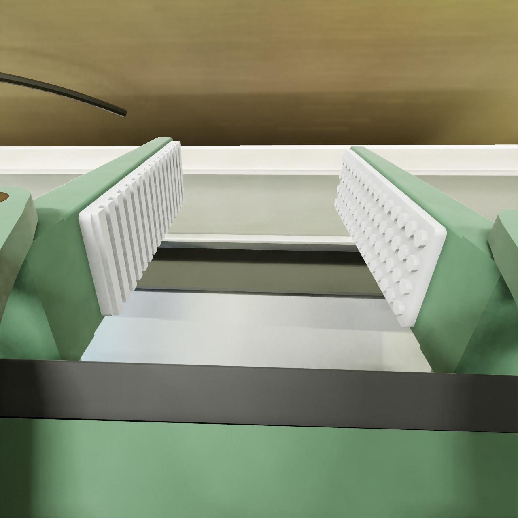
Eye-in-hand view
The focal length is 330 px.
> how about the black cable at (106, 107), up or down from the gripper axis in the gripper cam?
up
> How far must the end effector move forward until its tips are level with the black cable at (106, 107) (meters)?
about 0.104 m
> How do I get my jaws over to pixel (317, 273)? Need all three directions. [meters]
right by 0.055 m; down by 0.135 m; forward by 0.149 m
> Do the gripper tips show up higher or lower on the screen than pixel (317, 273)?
higher
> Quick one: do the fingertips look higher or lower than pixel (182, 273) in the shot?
higher
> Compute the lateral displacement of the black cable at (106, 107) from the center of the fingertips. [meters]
left by 0.095 m
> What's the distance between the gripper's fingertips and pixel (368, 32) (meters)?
about 0.129 m
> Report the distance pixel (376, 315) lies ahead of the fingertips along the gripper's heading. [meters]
about 0.145 m
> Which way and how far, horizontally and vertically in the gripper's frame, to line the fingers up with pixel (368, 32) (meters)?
right by 0.060 m; up by 0.052 m
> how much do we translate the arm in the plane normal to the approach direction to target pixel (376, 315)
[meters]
right by 0.120 m; down by 0.183 m
